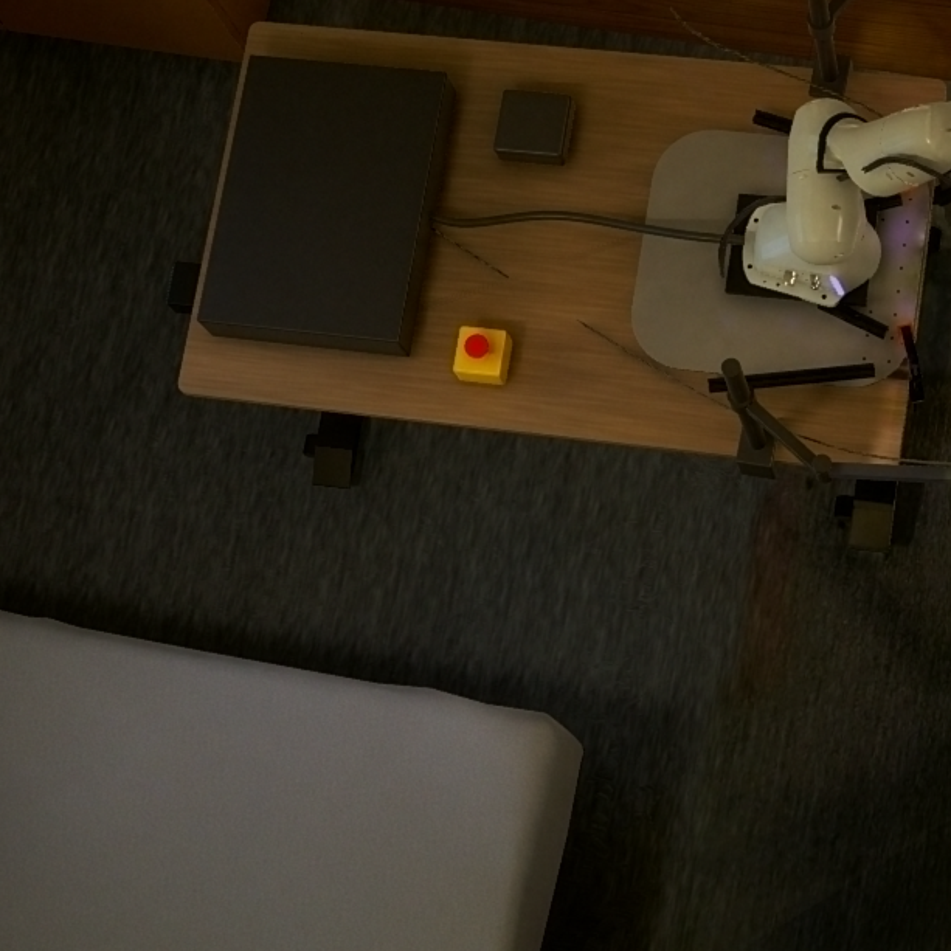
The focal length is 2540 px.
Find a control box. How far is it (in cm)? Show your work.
Pixel: (359, 256)
Edges: (301, 345), (352, 63)
Size in the image = √((352 − 301)² + (345 − 63)²) = 287 px
Real size ≈ 49.2 cm
Distance from the camera = focal length × real size ÷ size in the image = 2540 × 49.2 ÷ 287 = 435.4 cm
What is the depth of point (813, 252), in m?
3.77
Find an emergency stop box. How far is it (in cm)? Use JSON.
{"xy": [473, 362], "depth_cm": 416.8}
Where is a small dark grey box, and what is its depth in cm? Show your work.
Pixel: (531, 115)
Edges: (498, 123), (570, 131)
Size in the image = √((570 − 498)² + (131 − 123)²) = 72 px
Real size ≈ 12.3 cm
Distance from the camera = focal length × real size ÷ size in the image = 2540 × 12.3 ÷ 72 = 433.9 cm
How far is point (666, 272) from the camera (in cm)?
421.5
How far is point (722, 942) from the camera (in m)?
4.65
